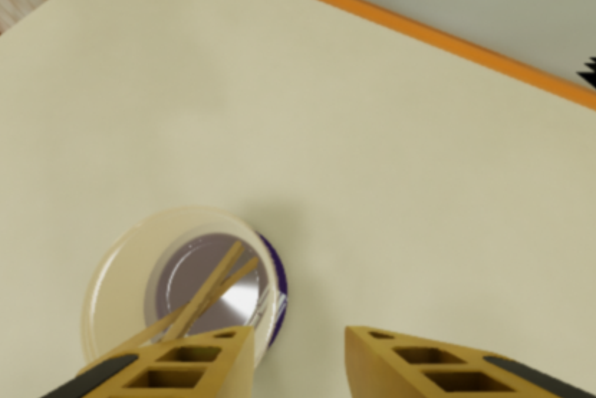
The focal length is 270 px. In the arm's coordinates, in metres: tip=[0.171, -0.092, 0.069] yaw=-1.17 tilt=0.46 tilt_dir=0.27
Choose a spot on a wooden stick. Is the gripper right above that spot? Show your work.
Wooden stick: at (194, 303)
Spot straight below the gripper: (273, 301)
Error right in the image ≈ -0.050 m
Error up in the image ≈ 0.004 m
Image right, in the arm's axes = (cos(yaw), sin(yaw)) = (cos(-1.17), sin(-1.17)) = (0.390, -0.921)
Image up, in the arm's axes = (-sin(yaw), cos(yaw)) = (0.921, 0.390)
Move = error right * image right + error up * image up = -0.050 * (0.390, -0.921) + 0.004 * (0.921, 0.390) = (-0.016, 0.048) m
New position = tip + move = (0.171, -0.092) + (-0.016, 0.048) = (0.155, -0.044) m
Distance to move = sqrt((-0.016)^2 + 0.048^2) = 0.051 m
Lined up (within 0.02 m)? 0.051 >= 0.02, so no
